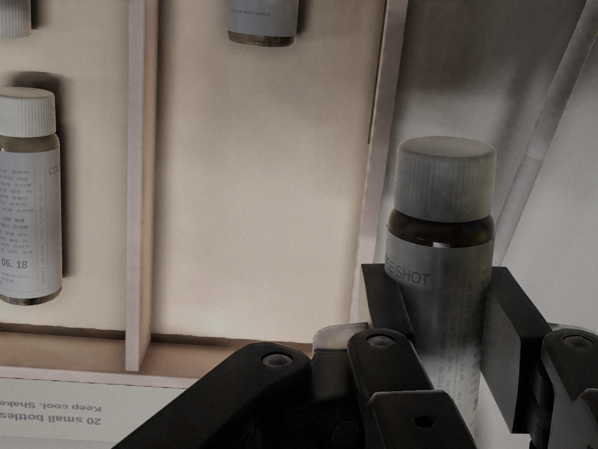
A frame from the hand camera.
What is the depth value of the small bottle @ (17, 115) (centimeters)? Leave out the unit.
24.5
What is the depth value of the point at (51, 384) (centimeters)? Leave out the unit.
27.8
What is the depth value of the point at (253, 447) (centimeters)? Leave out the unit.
12.3
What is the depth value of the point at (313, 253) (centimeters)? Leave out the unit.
28.9
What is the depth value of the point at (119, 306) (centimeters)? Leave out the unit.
29.6
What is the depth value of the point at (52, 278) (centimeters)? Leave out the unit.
27.0
